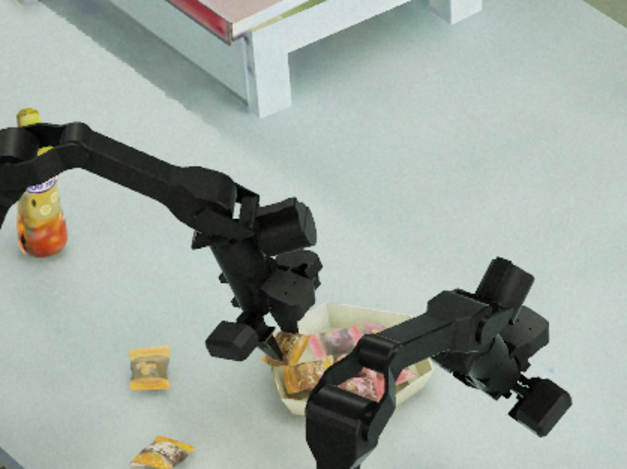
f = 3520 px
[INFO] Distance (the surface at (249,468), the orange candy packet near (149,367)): 22 cm
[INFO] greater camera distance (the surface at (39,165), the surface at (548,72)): the surface at (548,72)
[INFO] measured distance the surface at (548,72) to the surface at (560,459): 82 cm
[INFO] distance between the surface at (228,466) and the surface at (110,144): 44 cm
